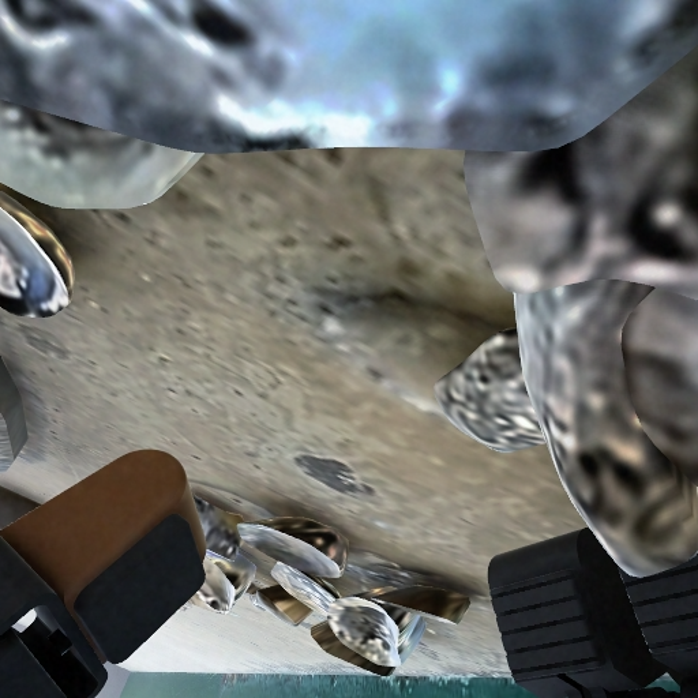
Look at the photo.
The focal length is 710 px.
How far back from the lens is the oyster shell at pixel column 370, row 629?
a: 35 centimetres
b: 19 centimetres
-> a
I need to know: is pixel column 611, row 620 nearer the camera than pixel column 210, row 547 is?
a: Yes
b: No
-> a
what depth is pixel column 468, row 27 at
a: 5 centimetres
b: 12 centimetres
c: 3 centimetres
d: 8 centimetres
-> a
Verify: pixel column 218, row 51 has smaller depth from the camera than pixel column 597, row 690.
a: Yes
b: No
-> a
How far off is pixel column 571, row 661 from whoever took this picture?
a: 13 centimetres
b: 8 centimetres
c: 5 centimetres
d: 22 centimetres
-> a
